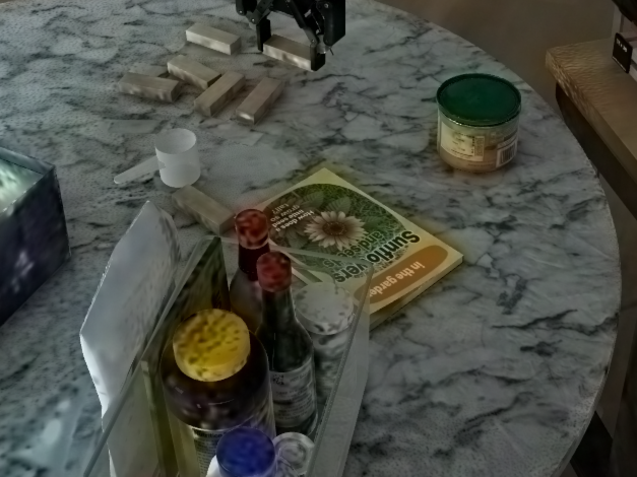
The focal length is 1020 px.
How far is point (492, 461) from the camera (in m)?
0.81
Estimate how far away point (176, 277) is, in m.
1.01
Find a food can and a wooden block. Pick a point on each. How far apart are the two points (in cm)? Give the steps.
Food can: pixel (481, 97), depth ≈ 108.2 cm
Wooden block: pixel (204, 211), depth ≈ 106.1 cm
Gap across the image ≈ 31.6 cm
Depth gap = 108.2 − 106.1 = 2.1 cm
Straight-line distance = √(gap across the image² + depth gap²) = √(31.6² + 2.1²) = 31.7 cm
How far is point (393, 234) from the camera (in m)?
1.01
